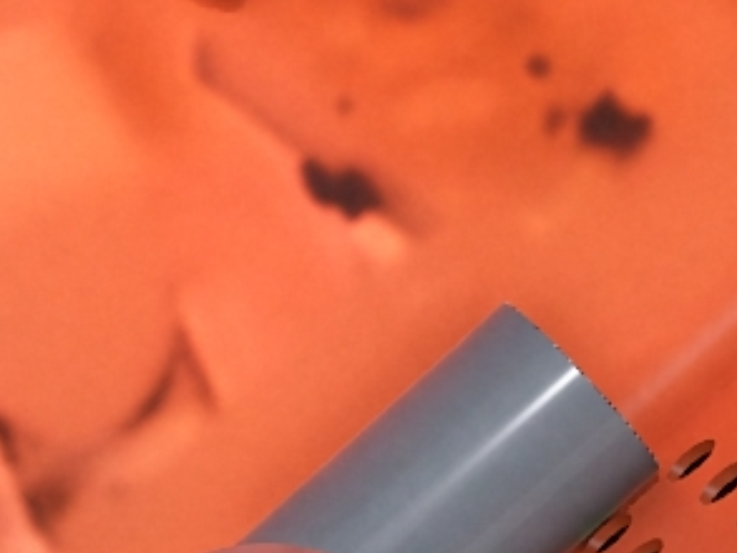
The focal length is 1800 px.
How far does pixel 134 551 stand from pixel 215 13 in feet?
0.256

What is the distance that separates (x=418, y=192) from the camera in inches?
10.19

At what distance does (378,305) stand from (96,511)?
0.050 meters

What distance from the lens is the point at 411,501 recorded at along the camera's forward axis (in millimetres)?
230

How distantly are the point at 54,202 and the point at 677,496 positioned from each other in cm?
9.5

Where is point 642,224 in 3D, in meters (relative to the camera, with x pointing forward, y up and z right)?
(0.261, 0.007, 0.039)

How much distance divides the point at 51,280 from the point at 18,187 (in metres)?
0.014

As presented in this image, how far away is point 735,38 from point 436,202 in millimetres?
49

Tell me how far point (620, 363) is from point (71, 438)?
7.9cm

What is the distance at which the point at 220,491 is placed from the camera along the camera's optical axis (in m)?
0.258

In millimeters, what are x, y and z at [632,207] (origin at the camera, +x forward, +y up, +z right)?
(261, 10, 38)

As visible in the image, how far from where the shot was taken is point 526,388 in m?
0.231

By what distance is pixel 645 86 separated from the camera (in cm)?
26.0

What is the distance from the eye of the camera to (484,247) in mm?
260

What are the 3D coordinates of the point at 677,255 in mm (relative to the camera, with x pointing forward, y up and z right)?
(262, 3, 44)

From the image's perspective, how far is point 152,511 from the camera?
25.8 cm

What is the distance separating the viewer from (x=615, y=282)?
0.261m

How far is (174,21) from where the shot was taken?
0.256m
